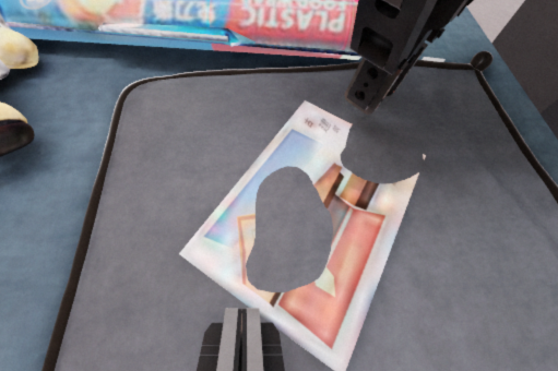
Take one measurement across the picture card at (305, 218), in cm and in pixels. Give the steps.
Physical size: about 9.5 cm
Endpoints: (245, 173), (381, 275)
Size in pixels = sqrt((381 - 245)^2 + (275 - 173)^2) = 170 px
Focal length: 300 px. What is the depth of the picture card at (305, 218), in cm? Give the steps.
Depth = focal length * physical size / size in pixels = 300 * 9.5 / 170 = 16.8 cm
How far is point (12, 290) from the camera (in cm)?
15.7
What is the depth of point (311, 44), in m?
0.229
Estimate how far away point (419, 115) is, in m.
0.215
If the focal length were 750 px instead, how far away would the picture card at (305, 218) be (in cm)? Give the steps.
Depth = focal length * physical size / size in pixels = 750 * 9.5 / 170 = 41.9 cm
